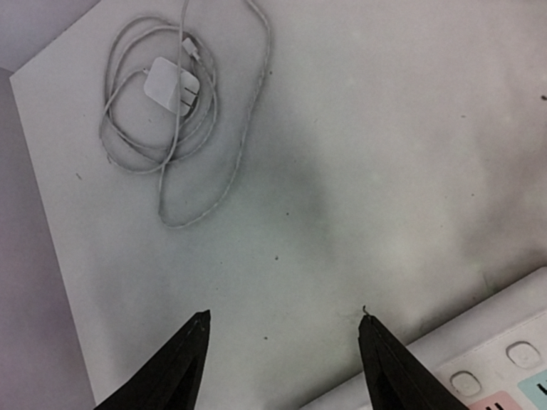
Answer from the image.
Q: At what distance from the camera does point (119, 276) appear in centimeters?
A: 28 cm
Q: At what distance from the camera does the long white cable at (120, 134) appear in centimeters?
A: 27 cm
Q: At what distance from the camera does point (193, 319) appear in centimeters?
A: 8 cm
